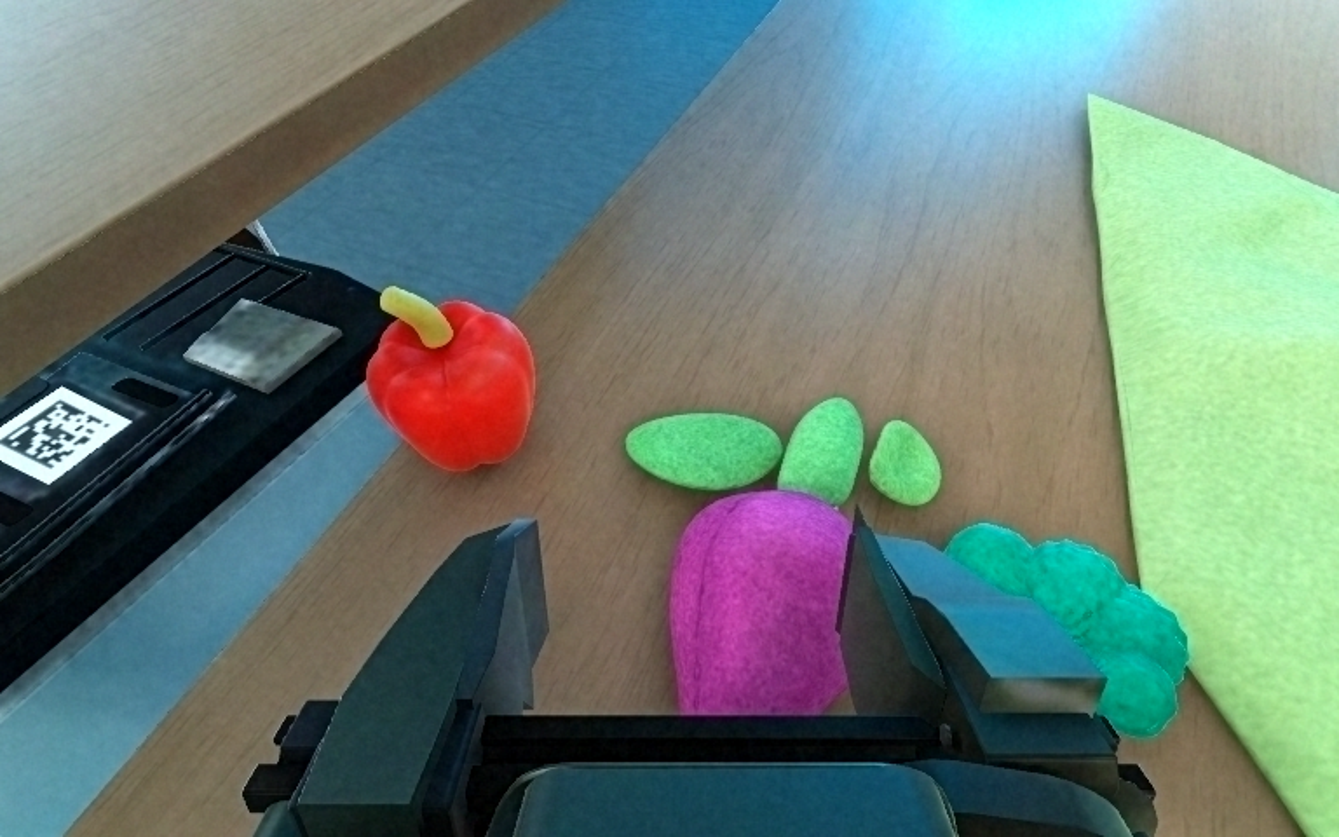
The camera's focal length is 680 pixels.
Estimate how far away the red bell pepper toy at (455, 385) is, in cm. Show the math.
True span ≈ 4.7 cm
Edges: (367, 366), (533, 402)
Span in pixels = √((533 - 367)² + (402 - 366)²) = 170 px
Distance from the camera = focal length × true span / span in pixels = 680 × 4.7 / 170 = 18.8 cm
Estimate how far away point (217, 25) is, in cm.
20.1
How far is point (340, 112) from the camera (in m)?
0.181
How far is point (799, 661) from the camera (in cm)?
14.9
